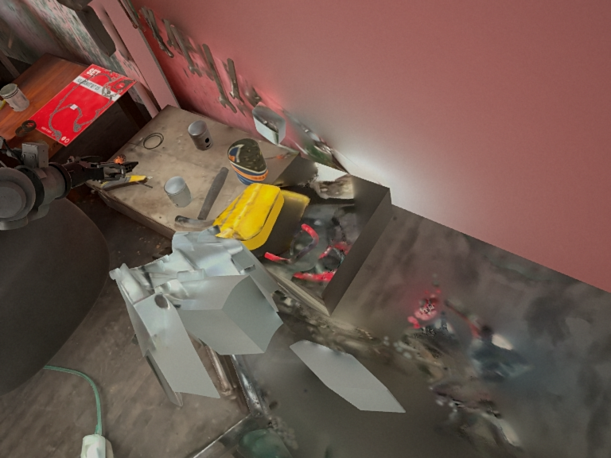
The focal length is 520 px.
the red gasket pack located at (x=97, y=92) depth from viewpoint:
1.65 meters
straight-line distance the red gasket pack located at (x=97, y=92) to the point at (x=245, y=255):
0.90 meters
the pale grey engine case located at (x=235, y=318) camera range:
0.94 meters
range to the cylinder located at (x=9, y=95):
1.64 meters
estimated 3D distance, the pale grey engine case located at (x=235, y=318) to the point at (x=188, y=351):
0.11 meters
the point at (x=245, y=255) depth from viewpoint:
1.12 meters
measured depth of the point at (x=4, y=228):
0.91 meters
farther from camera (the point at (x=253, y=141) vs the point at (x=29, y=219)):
the point at (x=253, y=141)
